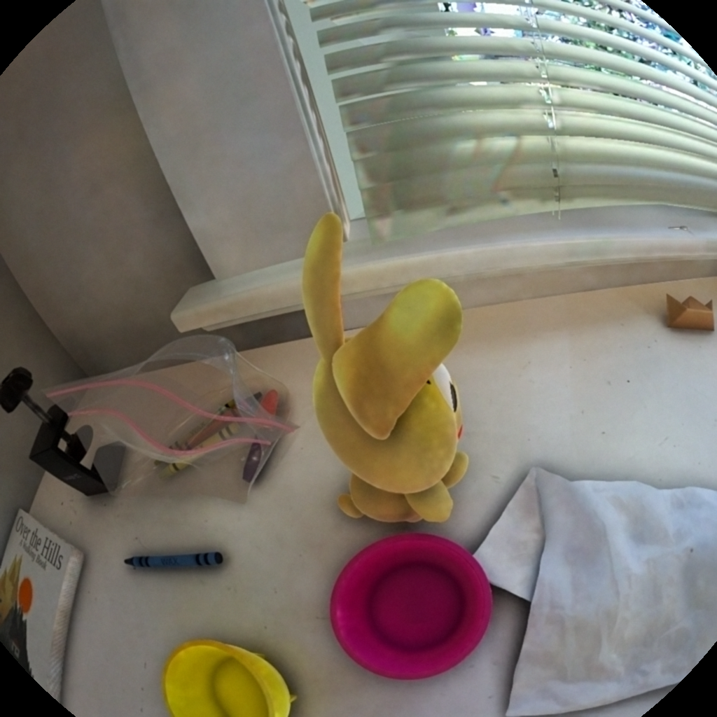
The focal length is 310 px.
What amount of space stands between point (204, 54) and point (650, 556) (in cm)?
34.6

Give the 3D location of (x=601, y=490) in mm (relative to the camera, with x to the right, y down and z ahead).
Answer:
(107, 58, 101)

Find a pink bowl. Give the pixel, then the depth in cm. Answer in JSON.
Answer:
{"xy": [401, 580], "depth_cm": 11.7}

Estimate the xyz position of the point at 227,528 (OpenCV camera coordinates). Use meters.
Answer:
(-0.078, 0.102, 0.158)

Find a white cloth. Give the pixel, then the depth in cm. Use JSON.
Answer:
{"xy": [596, 596], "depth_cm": 7.3}

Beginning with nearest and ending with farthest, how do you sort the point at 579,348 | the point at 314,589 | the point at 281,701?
the point at 281,701 → the point at 314,589 → the point at 579,348

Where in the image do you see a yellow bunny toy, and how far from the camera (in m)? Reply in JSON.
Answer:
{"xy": [399, 431], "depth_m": 0.080}

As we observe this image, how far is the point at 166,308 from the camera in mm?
257

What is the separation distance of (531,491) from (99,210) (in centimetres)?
36.2

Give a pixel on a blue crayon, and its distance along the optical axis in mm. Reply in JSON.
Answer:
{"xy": [196, 560], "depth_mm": 137}

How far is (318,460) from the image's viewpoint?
0.595 ft

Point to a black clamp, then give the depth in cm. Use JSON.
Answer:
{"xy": [91, 479], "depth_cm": 17.3}

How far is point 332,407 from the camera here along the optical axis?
0.09 meters

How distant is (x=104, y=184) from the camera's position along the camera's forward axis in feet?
0.55

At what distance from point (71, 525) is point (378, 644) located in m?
0.28

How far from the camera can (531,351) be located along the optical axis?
0.20 meters

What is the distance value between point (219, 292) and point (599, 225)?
288mm

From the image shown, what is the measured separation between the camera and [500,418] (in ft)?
0.56

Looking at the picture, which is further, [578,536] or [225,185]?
[225,185]

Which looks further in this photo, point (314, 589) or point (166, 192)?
point (166, 192)

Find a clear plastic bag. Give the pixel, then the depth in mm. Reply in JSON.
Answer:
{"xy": [143, 440], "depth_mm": 121}

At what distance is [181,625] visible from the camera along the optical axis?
11.3 cm

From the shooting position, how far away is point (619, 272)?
0.708ft
